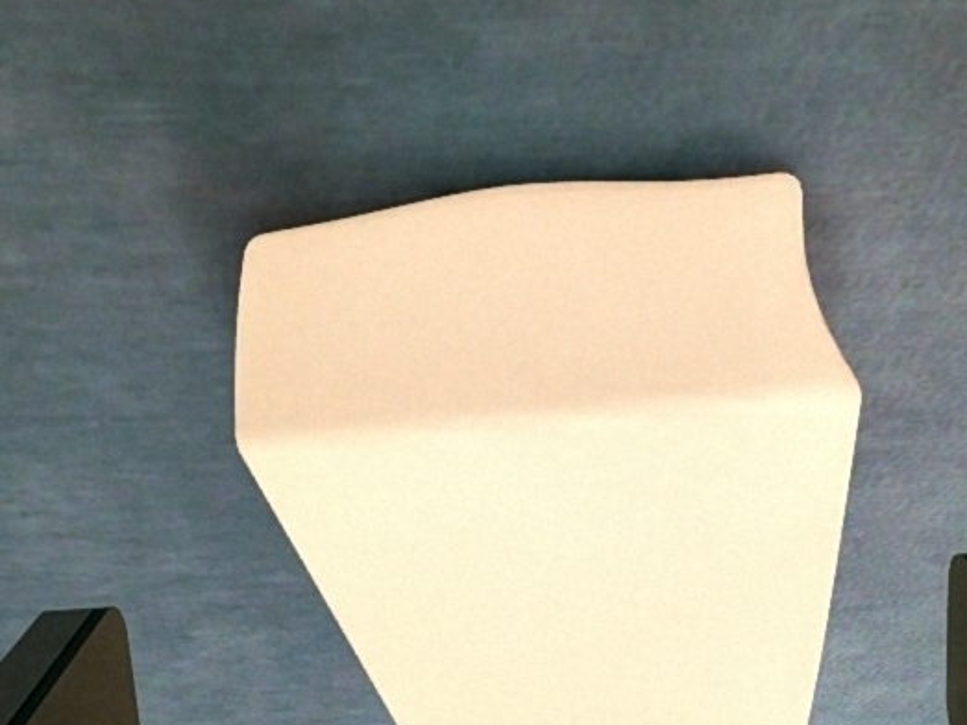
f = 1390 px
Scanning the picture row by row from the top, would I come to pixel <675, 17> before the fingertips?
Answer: yes
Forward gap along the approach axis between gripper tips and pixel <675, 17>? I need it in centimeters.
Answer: 4.9cm
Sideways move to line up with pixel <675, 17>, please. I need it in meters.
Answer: right 0.019m
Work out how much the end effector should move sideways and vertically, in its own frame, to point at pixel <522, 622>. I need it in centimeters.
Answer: left 0.3cm and down 3.2cm
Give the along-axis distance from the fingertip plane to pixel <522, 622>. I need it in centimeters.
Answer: 7.9cm
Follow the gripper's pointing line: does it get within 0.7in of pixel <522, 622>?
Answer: no
